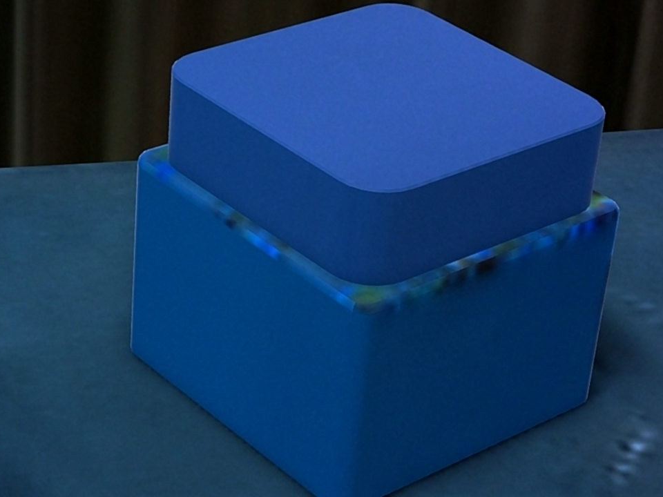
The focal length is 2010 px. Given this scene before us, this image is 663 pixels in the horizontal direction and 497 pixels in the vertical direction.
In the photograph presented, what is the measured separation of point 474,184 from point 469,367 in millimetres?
36

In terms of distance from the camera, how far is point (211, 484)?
0.353 metres

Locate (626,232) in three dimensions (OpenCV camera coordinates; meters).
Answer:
(0.065, -0.003, 0.445)

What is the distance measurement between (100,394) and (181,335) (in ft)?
0.063

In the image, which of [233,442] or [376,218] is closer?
[376,218]

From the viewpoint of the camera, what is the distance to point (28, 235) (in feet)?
1.386

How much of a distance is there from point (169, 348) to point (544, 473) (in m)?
0.073

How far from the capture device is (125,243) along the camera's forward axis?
0.423 m

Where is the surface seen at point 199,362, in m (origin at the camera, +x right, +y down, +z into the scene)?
(-0.024, 0.021, 0.369)

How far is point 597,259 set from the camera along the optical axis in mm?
366

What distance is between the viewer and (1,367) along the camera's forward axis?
0.379 meters

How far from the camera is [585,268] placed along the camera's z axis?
364 millimetres

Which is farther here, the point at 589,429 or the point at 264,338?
the point at 589,429

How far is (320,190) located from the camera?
330 mm

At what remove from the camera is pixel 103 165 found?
0.452m

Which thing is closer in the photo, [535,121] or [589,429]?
[535,121]

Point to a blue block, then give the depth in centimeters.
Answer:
[291,284], 34.0 centimeters
